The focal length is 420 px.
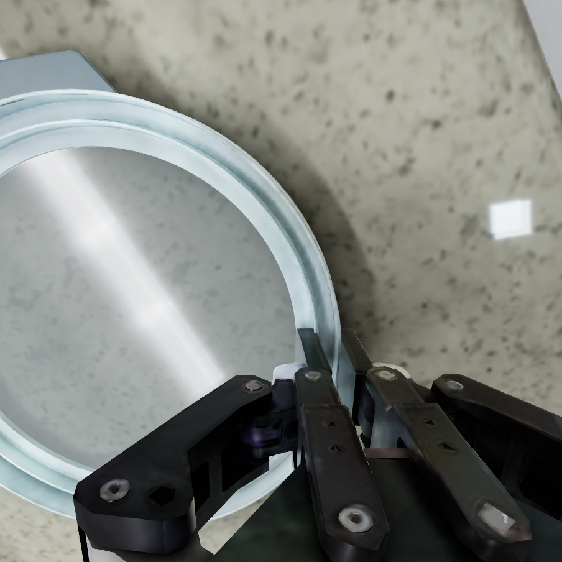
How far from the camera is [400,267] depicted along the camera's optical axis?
17.0 cm

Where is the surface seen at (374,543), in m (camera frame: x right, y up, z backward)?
(0.015, -0.042, -0.066)

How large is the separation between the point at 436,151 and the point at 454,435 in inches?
4.11

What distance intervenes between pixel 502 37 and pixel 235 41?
9.0 cm

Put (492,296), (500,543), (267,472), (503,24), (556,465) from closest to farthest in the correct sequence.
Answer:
(500,543) < (556,465) < (503,24) < (492,296) < (267,472)

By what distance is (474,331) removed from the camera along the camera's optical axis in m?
0.17

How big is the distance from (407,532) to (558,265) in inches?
5.24

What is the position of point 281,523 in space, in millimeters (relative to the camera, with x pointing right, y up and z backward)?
(0, -46, -78)

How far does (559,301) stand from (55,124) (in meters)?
0.20

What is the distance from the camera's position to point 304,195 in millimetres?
164

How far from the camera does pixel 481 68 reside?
0.486 feet

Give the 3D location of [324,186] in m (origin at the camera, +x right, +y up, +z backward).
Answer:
(0.017, 0.036, -0.163)

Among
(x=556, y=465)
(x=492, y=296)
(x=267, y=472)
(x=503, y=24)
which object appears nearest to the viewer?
(x=556, y=465)

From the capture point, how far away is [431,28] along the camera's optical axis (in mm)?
146

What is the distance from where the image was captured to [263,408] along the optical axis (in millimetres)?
115

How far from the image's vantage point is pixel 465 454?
0.288 ft

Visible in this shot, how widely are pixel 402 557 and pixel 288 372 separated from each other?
72 millimetres

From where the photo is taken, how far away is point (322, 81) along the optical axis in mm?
153

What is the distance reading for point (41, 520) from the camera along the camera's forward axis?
224 mm

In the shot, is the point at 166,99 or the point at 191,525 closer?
the point at 191,525

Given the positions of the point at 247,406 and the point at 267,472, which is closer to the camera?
the point at 247,406

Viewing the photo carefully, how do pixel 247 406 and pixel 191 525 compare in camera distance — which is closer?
pixel 191 525

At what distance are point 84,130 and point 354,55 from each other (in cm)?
10.0
